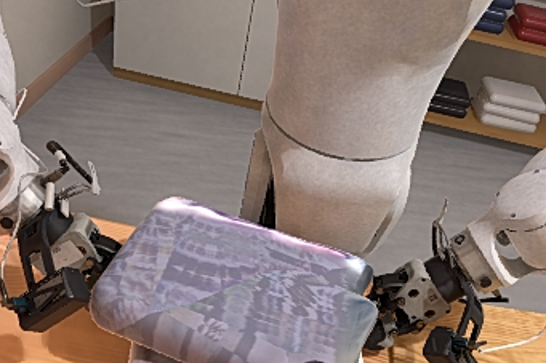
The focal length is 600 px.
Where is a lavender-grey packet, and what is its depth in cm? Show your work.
Location: (224, 299)
Endpoints: (121, 247), (361, 348)
Span in the image = √((361 - 121)² + (348 - 247)²) = 260 px
Real span ≈ 26.9 cm
Distance = focal length · real span / span in the image = 600 · 26.9 / 260 = 62.1 cm
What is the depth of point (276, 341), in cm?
58.3
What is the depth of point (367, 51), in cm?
68.5
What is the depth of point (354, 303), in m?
0.653
